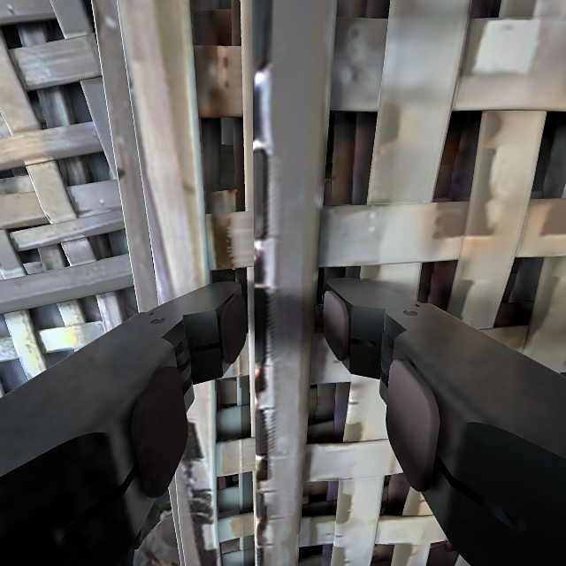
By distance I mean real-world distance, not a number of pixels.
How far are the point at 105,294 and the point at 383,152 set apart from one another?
339mm

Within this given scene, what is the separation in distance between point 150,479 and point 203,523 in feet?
0.698

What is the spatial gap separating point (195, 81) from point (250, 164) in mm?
45

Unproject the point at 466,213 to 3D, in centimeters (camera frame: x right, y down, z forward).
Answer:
(10.3, -3.9, 14.8)

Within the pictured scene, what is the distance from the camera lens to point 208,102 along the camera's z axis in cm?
13.2

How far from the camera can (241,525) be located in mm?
232

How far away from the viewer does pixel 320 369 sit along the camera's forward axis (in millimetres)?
175

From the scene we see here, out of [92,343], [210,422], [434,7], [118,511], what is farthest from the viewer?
[210,422]

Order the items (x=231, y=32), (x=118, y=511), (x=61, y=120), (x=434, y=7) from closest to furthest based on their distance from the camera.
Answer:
(x=118, y=511) → (x=434, y=7) → (x=231, y=32) → (x=61, y=120)

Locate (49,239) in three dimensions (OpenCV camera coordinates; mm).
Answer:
(-259, -48, 291)

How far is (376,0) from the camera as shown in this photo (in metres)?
0.129

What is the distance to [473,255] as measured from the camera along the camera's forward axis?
153 mm

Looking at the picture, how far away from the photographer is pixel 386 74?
0.404 ft

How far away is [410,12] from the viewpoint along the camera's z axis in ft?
0.381

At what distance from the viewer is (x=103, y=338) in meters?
0.086

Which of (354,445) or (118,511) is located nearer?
(118,511)

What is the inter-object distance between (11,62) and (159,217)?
0.283 meters

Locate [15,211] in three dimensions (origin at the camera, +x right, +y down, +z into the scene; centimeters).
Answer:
(-28.6, -7.6, 28.1)

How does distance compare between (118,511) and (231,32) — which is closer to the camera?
(118,511)

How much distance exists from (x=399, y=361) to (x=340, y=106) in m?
0.122

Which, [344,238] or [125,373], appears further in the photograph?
[344,238]

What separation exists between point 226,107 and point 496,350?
5.97 inches

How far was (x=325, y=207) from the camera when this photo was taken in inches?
5.53
